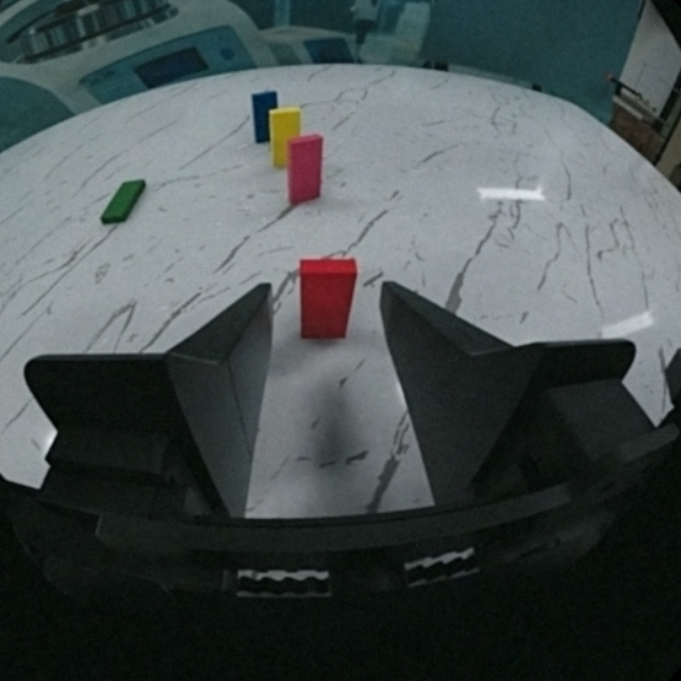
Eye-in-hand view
Q1. Need depth of the crimson domino near (302, 167) from the camera. A rough figure will do.
A1. 17 centimeters.

Q2. How far is the green domino near (112, 212) from me, looking through this camera? A rough figure will do.
A2. 17 centimeters.

Q3. Find the distance between the crimson domino near (302, 167) and the red domino near (320, 284). A rough figure will do.
A3. 10 centimeters.

Q4. What depth would a depth sensor at the camera report for the red domino near (320, 284)? A rough figure will do.
A4. 11 centimeters.

Q5. Please give distance of the spot at (357, 152) from the green domino near (112, 212). A rough figure will do.
A5. 19 centimeters.

Q6. Can you tell me which is farther away, the spot at (65, 68) or the spot at (479, 20)?
A6. The spot at (479, 20).

Q7. At what distance from the camera does the spot at (357, 152) appear? A rough figure will do.
A7. 24 centimeters.

